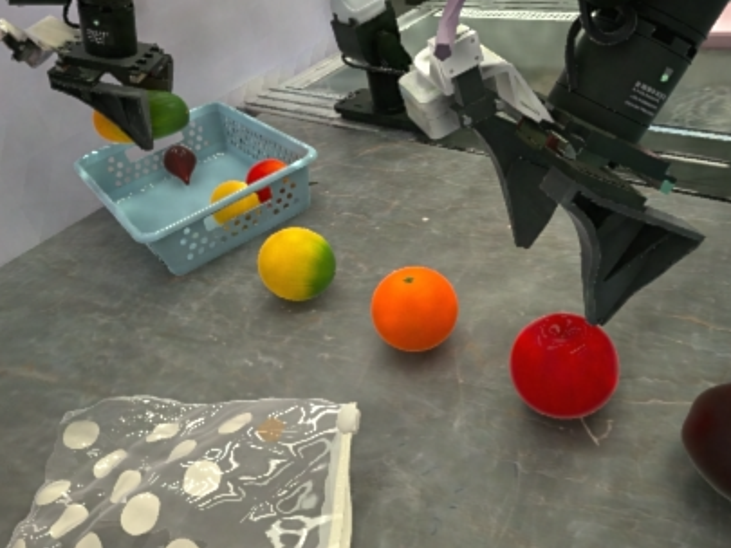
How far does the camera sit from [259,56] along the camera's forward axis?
1.148 m

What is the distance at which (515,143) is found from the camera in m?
0.410

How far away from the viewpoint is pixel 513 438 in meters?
0.466

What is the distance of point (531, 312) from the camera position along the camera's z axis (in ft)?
1.862

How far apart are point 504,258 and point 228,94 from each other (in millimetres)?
687

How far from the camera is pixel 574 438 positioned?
0.455 metres

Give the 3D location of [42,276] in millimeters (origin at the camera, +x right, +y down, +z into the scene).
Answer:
(-410, 4, 800)

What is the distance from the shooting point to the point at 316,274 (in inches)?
24.07

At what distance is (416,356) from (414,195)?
275 mm

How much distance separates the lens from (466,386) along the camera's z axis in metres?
0.515

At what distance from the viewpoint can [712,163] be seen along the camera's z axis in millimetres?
690

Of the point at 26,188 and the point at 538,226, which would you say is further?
the point at 26,188

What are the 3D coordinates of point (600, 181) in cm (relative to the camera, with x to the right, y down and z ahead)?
(11.1, -4.4, 29.7)

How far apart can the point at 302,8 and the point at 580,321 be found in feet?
3.127

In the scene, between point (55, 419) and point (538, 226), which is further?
point (55, 419)

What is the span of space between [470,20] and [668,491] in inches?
41.52

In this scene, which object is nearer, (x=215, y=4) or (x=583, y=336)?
(x=583, y=336)
